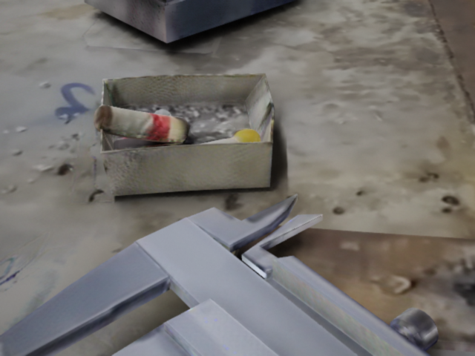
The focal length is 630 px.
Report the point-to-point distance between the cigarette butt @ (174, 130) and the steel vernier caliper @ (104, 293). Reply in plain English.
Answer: I get 8.3 cm.
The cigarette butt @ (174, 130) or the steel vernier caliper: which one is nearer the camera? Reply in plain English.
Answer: That's the steel vernier caliper.
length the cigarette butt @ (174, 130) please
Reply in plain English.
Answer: About 3.0 cm.
